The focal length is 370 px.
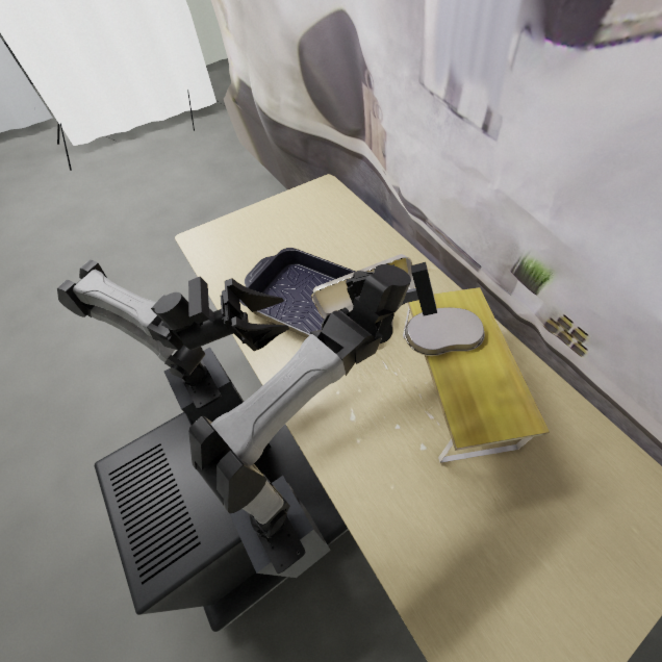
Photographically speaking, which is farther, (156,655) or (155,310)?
(156,655)

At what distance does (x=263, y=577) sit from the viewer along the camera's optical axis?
4.219 ft

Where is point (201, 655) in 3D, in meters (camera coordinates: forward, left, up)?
(1.294, 0.435, -1.103)

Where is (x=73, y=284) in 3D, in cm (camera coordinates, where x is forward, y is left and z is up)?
(80.3, 53.4, 9.8)

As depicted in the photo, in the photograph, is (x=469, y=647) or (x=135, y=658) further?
(x=135, y=658)

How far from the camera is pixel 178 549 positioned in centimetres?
90.1

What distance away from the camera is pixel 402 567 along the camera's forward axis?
0.766 metres

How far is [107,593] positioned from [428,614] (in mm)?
1294

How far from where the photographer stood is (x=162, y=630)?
4.404 ft

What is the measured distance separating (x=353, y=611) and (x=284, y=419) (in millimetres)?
1208

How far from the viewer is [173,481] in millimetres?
990

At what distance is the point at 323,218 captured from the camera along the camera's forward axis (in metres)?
1.421

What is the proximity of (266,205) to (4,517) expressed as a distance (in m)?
1.665

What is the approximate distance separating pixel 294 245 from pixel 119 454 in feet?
2.758

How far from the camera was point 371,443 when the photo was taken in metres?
0.916

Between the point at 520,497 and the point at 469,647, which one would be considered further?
the point at 520,497

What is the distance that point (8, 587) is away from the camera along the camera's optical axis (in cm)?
145.7
